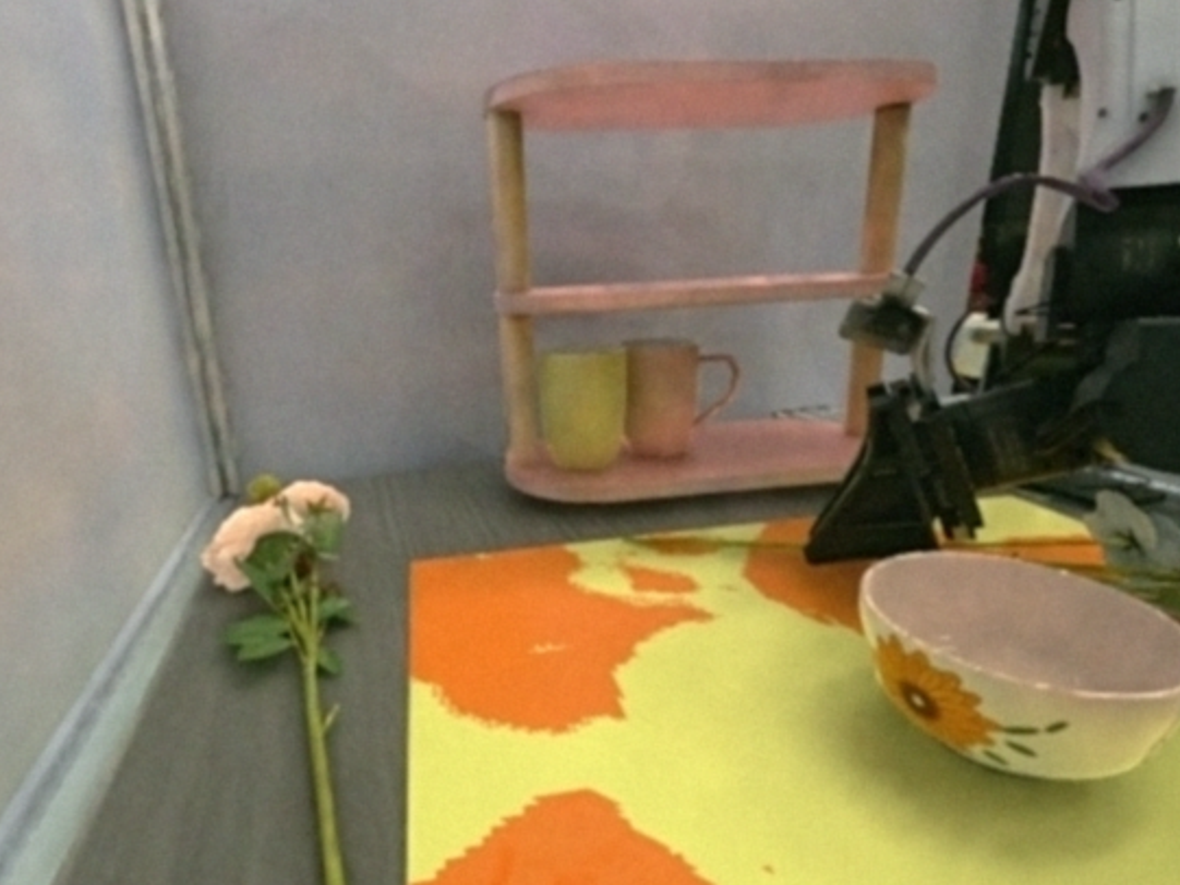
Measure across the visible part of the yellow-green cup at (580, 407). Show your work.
Actual span ≈ 7.9 cm
Opposite edges: (540, 407), (625, 407)
Span in pixels = 625 − 540 = 85 px
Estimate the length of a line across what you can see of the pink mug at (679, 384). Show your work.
Actual span ≈ 11.8 cm
Opposite edges: (676, 338), (684, 450)
Span in pixels = √((684 − 676)² + (450 − 338)²) = 112 px
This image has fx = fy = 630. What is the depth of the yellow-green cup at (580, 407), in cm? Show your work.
Depth = focal length × actual span / span in pixels = 630 × 7.9 / 85 = 58.6 cm
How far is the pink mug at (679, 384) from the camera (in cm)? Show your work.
Depth = focal length × actual span / span in pixels = 630 × 11.8 / 112 = 66.4 cm
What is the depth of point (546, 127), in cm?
61.2
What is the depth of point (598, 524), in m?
0.548
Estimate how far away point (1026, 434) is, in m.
0.352
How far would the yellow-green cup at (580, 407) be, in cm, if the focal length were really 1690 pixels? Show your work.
Depth = focal length × actual span / span in pixels = 1690 × 7.9 / 85 = 157.1 cm
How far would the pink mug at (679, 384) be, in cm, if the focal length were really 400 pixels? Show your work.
Depth = focal length × actual span / span in pixels = 400 × 11.8 / 112 = 42.1 cm
